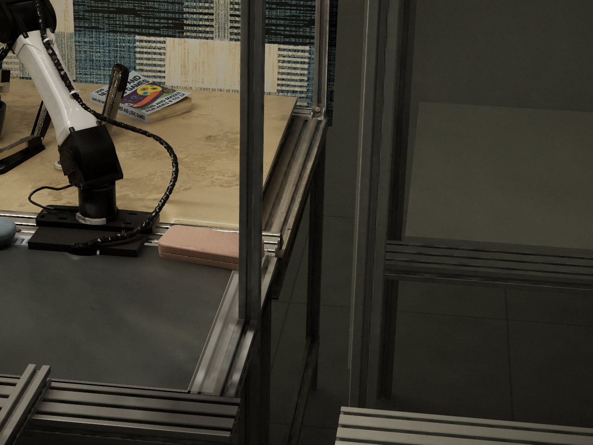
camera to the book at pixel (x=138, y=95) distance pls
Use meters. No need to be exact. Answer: 2.7 m, roughly.
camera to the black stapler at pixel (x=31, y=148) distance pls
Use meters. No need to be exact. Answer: 2.4 m, roughly.
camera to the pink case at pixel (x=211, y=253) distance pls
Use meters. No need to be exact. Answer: 2.0 m, roughly.
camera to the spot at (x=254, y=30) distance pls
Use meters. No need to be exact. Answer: 1.7 m, roughly.
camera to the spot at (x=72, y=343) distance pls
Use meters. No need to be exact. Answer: 1.8 m, roughly.
